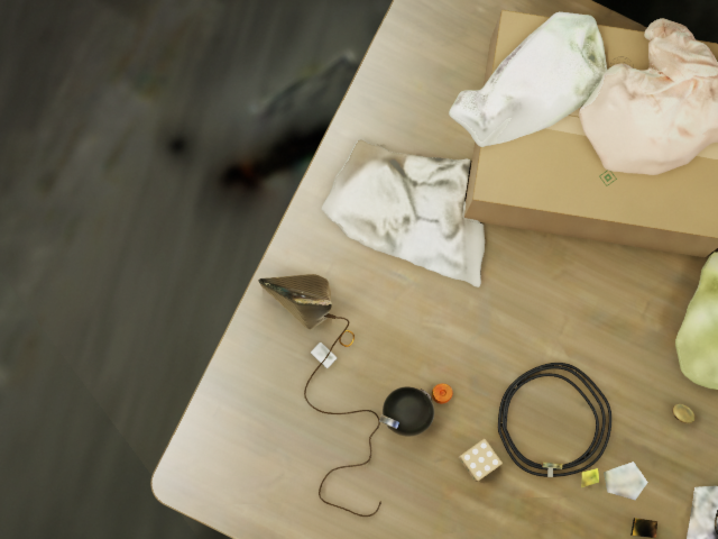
### Planning a pinch grasp on the small black round speaker at [414, 405]: how wide is it?
0.3 ft

### how far is the small black round speaker at [414, 405] from the brown cardboard box at [570, 185] in real life
1.6 ft

### What's the span of the white cloth at [370, 199] along its longest direction?
1.0 ft

### will need to grip the beige cube at [481, 455], how wide is it
0.2 ft

